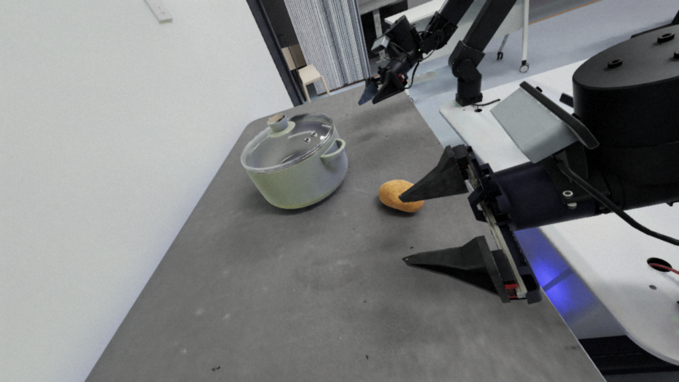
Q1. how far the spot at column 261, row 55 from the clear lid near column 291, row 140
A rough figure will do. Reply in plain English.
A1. 144 cm

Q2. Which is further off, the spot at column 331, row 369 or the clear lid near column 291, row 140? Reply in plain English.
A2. The clear lid near column 291, row 140 is farther.

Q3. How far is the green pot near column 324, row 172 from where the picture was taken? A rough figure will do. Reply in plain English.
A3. Around 48 cm.

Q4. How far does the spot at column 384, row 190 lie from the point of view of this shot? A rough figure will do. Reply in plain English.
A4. It's 44 cm away.

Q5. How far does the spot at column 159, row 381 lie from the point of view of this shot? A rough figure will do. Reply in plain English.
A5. Looks like 35 cm.

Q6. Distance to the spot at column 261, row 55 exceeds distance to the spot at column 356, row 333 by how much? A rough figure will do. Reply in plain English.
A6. About 122 cm.

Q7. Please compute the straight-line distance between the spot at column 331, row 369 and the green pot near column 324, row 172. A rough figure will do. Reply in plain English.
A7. The distance is about 34 cm.

